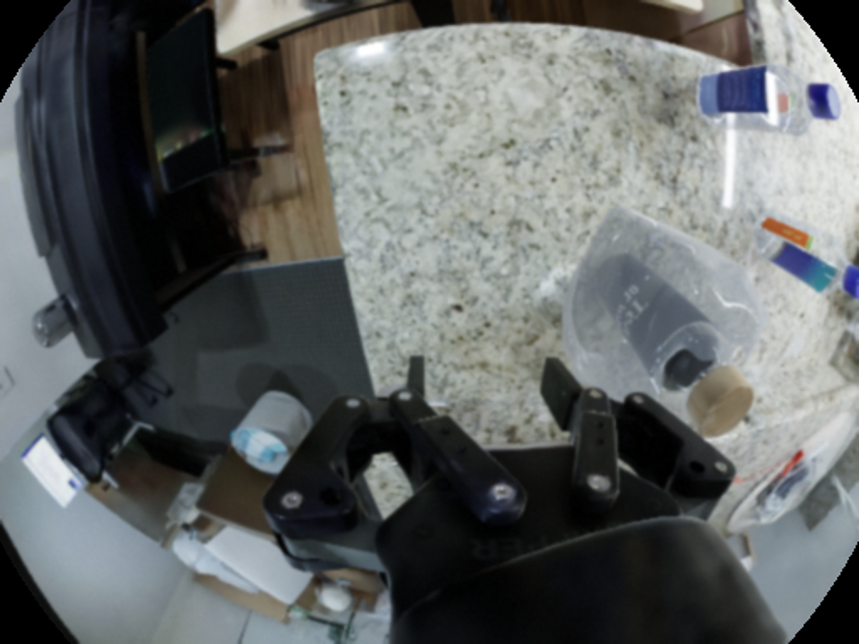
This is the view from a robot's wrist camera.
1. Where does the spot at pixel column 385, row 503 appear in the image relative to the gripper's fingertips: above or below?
below
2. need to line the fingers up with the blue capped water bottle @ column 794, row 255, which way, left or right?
right
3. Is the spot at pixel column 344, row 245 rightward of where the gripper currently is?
no
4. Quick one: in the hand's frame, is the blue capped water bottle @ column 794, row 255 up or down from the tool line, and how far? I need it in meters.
0.085 m up
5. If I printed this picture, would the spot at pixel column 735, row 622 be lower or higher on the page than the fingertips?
lower
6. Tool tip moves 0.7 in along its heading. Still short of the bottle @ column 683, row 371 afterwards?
no
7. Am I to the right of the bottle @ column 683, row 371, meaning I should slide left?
no
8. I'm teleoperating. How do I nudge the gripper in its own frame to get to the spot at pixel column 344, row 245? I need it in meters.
0.124 m left, 0.047 m up, 0.231 m forward
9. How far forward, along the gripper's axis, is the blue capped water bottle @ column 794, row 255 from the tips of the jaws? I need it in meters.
0.060 m
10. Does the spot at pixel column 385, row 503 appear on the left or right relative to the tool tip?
left
